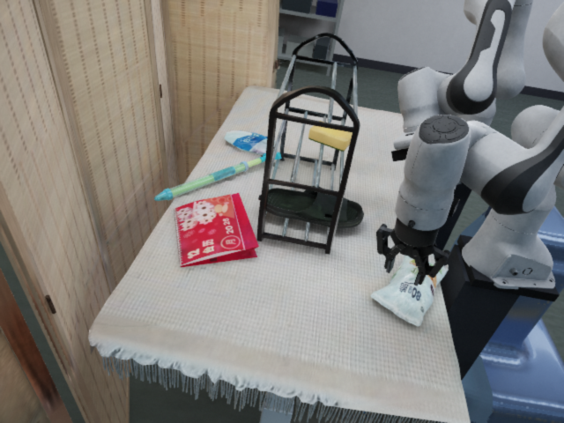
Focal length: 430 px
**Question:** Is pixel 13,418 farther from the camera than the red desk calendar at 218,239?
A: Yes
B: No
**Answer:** B

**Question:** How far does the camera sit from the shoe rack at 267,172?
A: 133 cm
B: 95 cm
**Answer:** B

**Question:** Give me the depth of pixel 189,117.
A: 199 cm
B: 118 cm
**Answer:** A

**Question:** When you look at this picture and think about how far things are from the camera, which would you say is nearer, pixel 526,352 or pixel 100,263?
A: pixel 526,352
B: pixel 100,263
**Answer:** B

